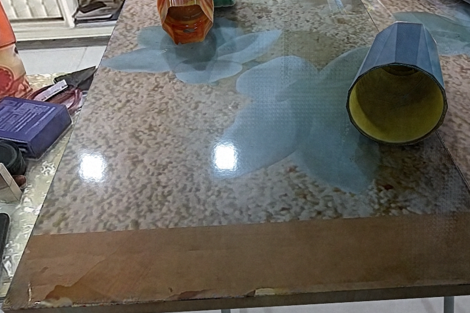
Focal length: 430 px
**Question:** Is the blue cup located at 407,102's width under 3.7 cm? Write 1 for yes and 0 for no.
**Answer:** 0

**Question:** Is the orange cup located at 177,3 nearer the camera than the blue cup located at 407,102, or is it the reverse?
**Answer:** Looking at the orange cup located at 177,3 and the blue cup located at 407,102, the camera sits closer to the blue cup.

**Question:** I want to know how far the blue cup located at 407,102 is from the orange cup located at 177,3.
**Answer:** Between the blue cup located at 407,102 and the orange cup located at 177,3, the distance is 26.7 cm.

